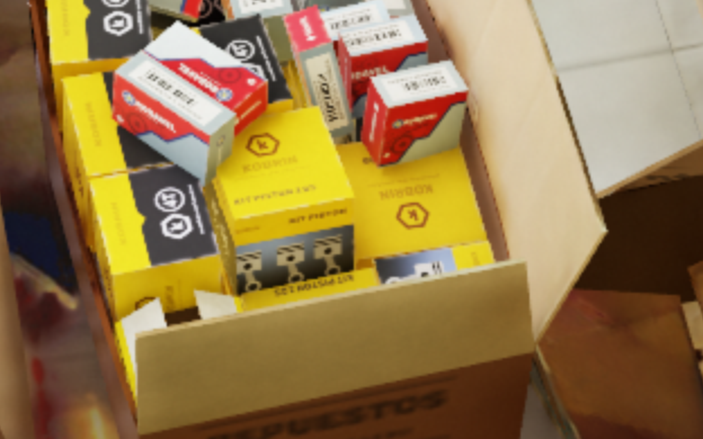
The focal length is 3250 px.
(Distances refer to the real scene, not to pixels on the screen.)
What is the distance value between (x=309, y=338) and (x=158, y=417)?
0.340 ft

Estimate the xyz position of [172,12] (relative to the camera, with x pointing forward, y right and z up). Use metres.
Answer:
(2.003, -0.110, 0.127)

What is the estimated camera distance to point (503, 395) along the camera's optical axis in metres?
1.891

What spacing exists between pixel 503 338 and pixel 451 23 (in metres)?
0.229

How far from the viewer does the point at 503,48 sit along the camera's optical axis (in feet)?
6.197

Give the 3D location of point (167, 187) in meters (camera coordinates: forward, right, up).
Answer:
(1.876, -0.106, 0.018)

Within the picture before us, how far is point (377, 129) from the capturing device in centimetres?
193.0

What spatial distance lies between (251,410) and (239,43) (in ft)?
0.777

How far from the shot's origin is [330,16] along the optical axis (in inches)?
77.69

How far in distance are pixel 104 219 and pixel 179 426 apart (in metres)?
0.130

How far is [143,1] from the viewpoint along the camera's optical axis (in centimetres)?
194.3

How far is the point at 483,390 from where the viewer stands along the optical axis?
188.0 centimetres

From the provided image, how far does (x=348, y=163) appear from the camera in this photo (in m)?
1.948

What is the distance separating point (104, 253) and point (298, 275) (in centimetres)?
11.5

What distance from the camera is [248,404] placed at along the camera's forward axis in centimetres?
182.2

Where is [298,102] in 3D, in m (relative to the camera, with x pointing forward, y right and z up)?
(2.027, -0.033, 0.073)

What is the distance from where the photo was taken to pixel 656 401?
8.112 ft
